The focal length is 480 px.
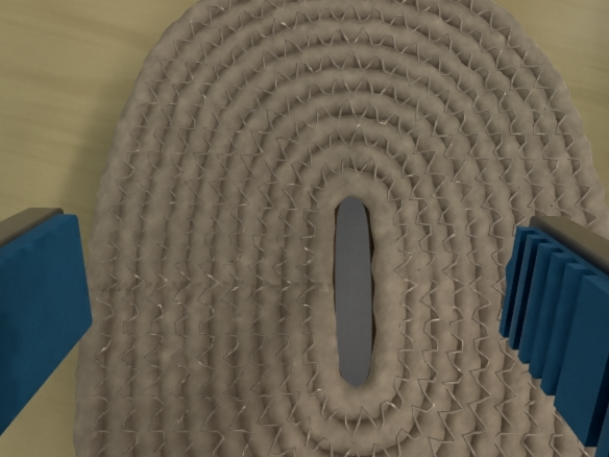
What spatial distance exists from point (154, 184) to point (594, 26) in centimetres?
24.9

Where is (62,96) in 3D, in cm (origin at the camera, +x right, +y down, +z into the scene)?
(-12.6, -6.8, 24.8)

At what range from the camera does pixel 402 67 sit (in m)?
0.16

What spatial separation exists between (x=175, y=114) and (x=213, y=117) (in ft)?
0.04

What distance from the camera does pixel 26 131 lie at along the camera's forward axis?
0.24m

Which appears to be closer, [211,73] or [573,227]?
[573,227]

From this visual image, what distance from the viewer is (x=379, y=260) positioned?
0.459 feet

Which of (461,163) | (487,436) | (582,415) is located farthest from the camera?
(461,163)

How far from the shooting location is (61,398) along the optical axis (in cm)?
21.8

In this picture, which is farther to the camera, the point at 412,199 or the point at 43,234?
the point at 412,199

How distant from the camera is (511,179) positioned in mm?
147

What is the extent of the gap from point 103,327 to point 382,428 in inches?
3.19

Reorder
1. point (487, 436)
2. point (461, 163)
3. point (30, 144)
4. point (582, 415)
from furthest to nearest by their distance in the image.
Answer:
1. point (30, 144)
2. point (461, 163)
3. point (487, 436)
4. point (582, 415)

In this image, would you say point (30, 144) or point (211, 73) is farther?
point (30, 144)

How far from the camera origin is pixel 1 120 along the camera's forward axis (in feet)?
0.80

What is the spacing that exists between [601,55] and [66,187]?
0.933ft

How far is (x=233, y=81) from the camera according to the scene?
153 mm

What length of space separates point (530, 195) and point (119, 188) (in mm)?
123

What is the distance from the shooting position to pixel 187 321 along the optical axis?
133mm

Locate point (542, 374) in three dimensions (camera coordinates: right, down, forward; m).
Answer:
(0.035, 0.022, 0.071)

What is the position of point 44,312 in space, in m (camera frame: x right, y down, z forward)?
(-0.039, 0.012, 0.071)

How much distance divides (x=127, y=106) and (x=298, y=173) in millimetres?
58

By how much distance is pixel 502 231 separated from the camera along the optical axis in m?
0.14
